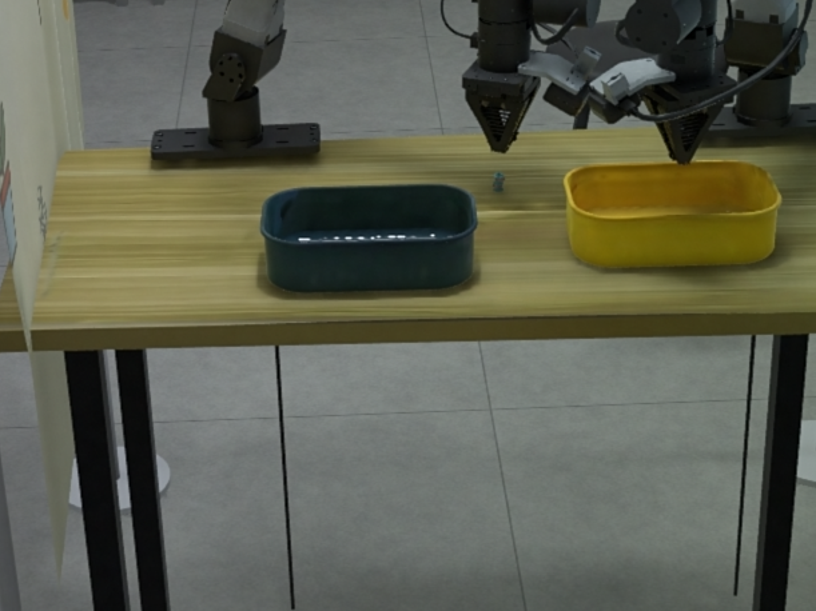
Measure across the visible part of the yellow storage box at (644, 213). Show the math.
True span: about 21.1 cm
Edges: (566, 216), (777, 210)
Apparent span = sqrt((777 - 566)^2 + (216 - 210)^2) = 211 px
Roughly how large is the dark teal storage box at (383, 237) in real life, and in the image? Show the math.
True span: about 20.9 cm
Edges: (264, 241), (473, 235)
Apparent span = sqrt((473 - 264)^2 + (241 - 235)^2) = 209 px
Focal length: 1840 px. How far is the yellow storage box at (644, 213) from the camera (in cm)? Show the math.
Depth = focal length * true span / apparent span = 1840 * 21.1 / 211 = 184.0 cm
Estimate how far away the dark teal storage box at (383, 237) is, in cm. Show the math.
Depth = focal length * true span / apparent span = 1840 * 20.9 / 209 = 184.0 cm
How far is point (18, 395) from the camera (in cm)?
315.9
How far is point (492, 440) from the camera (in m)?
2.97
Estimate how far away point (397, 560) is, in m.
2.69
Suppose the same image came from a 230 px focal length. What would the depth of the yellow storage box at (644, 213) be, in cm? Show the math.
Depth = focal length * true span / apparent span = 230 * 21.1 / 211 = 23.0 cm
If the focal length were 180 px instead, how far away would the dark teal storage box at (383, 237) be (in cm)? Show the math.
Depth = focal length * true span / apparent span = 180 * 20.9 / 209 = 18.0 cm
